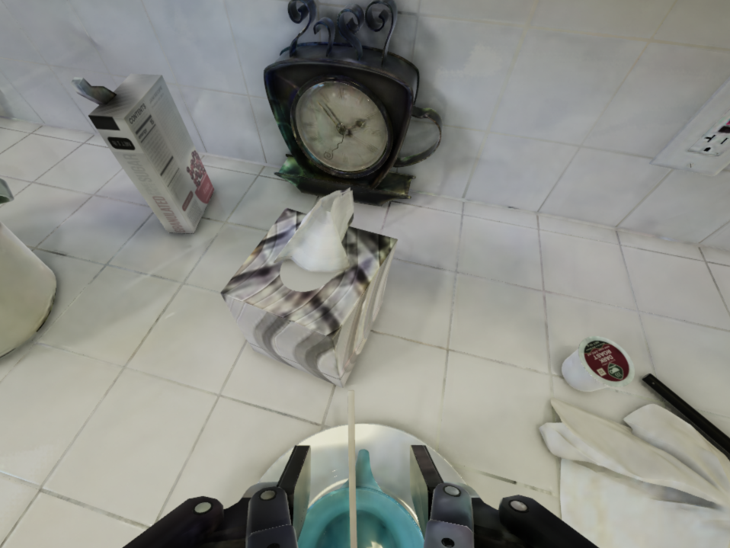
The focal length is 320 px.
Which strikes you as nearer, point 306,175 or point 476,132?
point 476,132

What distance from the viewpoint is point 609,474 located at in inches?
11.39

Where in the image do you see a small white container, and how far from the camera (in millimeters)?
[596,360], 307 millimeters

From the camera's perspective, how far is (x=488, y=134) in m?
0.411

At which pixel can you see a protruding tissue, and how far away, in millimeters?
[303, 247], 247 millimeters

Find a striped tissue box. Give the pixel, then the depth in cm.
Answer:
[273,314], 23.2 cm

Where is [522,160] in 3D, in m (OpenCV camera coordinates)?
(0.210, -0.153, 0.428)

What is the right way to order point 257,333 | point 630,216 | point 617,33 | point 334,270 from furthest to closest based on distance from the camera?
point 630,216 > point 617,33 > point 257,333 > point 334,270

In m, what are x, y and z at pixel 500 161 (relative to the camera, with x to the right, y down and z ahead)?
(0.184, -0.154, 0.437)

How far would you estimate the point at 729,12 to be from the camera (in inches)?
10.96

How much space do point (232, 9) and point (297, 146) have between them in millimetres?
160

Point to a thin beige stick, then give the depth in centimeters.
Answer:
(350, 415), 21.4 centimeters

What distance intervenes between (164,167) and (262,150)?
175mm

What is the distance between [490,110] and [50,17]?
0.593 meters

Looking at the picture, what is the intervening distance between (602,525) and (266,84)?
0.550 metres

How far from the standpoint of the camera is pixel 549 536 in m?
0.085

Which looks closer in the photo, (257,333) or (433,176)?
(257,333)

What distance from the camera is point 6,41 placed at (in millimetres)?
463

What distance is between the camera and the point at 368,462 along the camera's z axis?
0.753ft

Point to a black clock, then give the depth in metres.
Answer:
[323, 101], 0.377 metres

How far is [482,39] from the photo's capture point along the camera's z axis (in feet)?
1.092

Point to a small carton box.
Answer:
[161, 136]

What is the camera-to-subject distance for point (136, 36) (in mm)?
412
